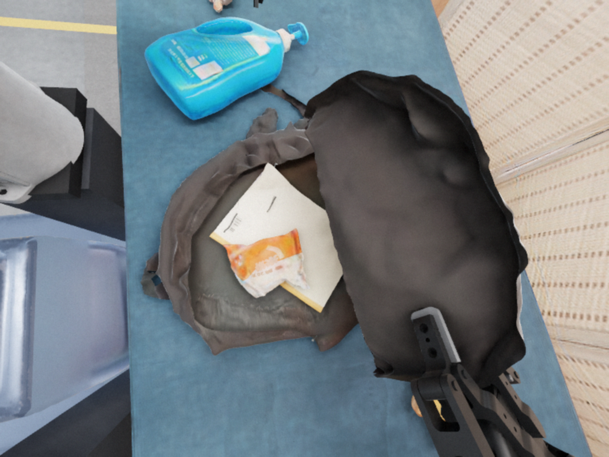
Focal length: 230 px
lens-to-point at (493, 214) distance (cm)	16.0
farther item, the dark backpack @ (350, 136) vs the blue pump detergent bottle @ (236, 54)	blue pump detergent bottle
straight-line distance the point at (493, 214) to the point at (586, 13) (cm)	61.0
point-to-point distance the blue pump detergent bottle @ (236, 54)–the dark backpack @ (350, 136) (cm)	29.6
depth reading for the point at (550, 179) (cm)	55.1
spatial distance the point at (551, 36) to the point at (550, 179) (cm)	29.7
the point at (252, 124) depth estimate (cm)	41.1
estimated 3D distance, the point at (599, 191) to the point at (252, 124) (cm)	69.1
